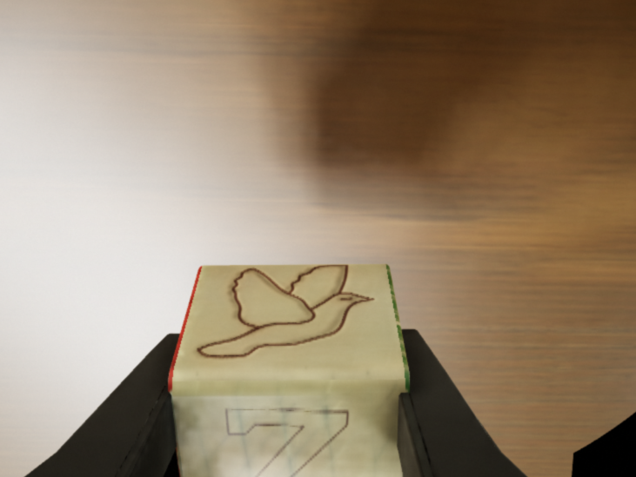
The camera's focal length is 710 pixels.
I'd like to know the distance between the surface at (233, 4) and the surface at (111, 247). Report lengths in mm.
59 mm.
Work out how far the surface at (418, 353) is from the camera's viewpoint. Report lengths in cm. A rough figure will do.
10 cm.
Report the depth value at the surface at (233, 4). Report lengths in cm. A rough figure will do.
13 cm.
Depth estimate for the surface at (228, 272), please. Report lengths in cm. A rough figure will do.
11 cm.
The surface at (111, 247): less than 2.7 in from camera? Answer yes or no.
No.
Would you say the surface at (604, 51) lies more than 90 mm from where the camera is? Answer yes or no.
Yes.
